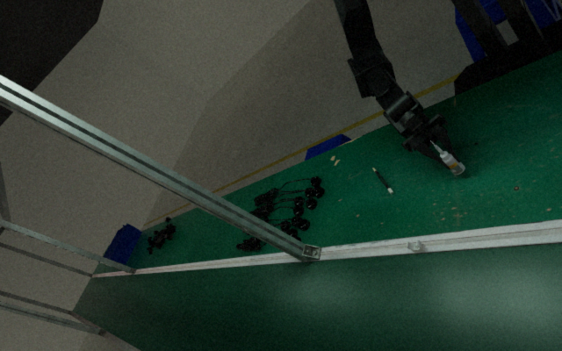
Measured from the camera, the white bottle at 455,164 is 666mm away.
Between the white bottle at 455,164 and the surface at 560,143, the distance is 174mm.
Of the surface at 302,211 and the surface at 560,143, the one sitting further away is the surface at 302,211.
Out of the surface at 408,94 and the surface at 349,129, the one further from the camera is the surface at 349,129.
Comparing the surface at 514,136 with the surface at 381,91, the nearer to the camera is the surface at 514,136.
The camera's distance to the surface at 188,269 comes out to 1627mm.
